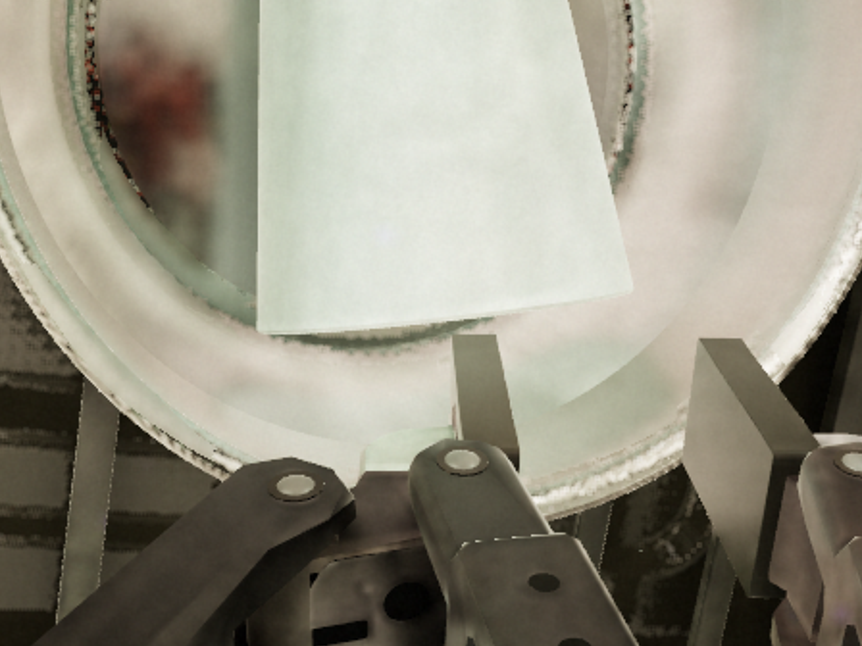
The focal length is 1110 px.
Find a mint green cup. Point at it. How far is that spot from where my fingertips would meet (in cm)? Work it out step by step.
Where the fingertips would meet: pixel (590, 393), depth ~ 17.1 cm
Mint green cup: pixel (399, 150), depth ~ 22.3 cm
Forward = object depth - fingertip depth = 22.3 - 17.1 = 5.2 cm
Right of the fingertips ~ -3.1 cm
Down from the fingertips ~ -4.8 cm
Straight-line distance = sqrt(forward**2 + right**2 + down**2) = sqrt(5.2**2 + (-3.1)**2 + (-4.8)**2) = 7.7 cm
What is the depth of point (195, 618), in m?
0.098
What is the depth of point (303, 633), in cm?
11.9
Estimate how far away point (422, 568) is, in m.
0.121
